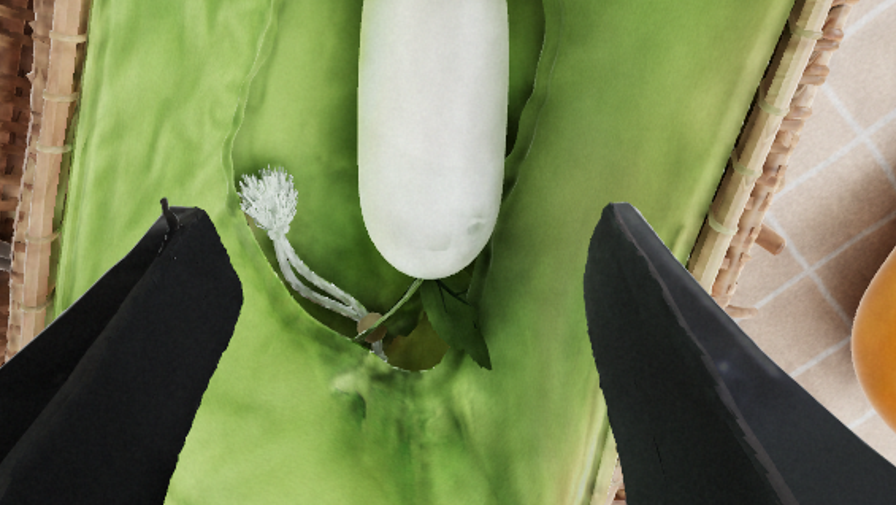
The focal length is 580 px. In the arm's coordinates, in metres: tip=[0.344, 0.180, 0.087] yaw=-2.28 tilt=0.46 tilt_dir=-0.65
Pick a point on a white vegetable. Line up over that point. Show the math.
White vegetable: pixel (405, 70)
Going straight down, the gripper lands at: (427, 146)
Error right in the image ≈ -0.007 m
Error up in the image ≈ 0.023 m
Image right, in the arm's axes = (cos(yaw), sin(yaw)) = (cos(-2.28), sin(-2.28)) = (-0.651, -0.759)
Image up, in the arm's axes = (-sin(yaw), cos(yaw)) = (0.759, -0.651)
Move = error right × image right + error up × image up = -0.007 × (-0.651, -0.759) + 0.023 × (0.759, -0.651) = (0.022, -0.010) m
Target = tip + move = (0.344, 0.180) + (0.022, -0.010) = (0.366, 0.170) m
Length of the move = √(0.022² + (-0.010)²) = 0.024 m
Lined up before moving (within 0.02 m)? 0.024 ≥ 0.02, so no
